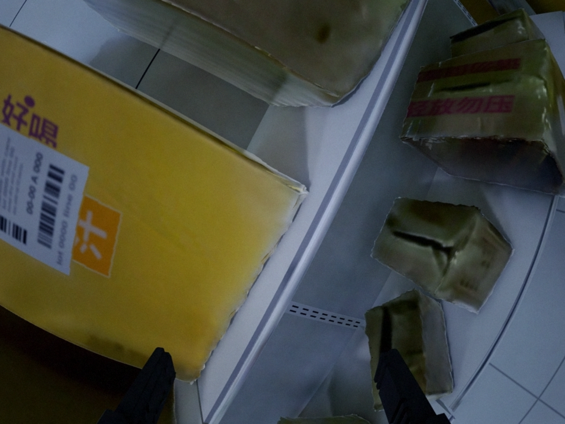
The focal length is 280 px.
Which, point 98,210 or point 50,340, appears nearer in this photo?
point 98,210

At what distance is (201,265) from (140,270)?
0.04 meters

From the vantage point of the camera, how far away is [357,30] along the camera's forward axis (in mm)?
155

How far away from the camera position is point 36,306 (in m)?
0.15

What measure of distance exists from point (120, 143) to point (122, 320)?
0.423ft

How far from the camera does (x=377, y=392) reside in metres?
0.33

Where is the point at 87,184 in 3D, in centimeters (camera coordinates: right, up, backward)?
(-11.6, 1.6, -13.7)

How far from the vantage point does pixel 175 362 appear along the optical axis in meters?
0.20

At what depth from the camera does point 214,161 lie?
0.15 metres

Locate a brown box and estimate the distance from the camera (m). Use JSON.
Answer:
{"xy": [474, 99], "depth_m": 0.323}

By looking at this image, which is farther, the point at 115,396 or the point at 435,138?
the point at 435,138

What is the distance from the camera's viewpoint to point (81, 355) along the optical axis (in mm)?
219

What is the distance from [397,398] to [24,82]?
9.36 inches

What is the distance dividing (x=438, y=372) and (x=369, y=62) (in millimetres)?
413

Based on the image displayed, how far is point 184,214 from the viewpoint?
6.35 inches

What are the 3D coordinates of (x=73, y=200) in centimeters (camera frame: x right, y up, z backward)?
(-12.7, 0.7, -13.7)

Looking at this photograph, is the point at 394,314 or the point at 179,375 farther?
the point at 394,314

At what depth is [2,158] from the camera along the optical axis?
111mm
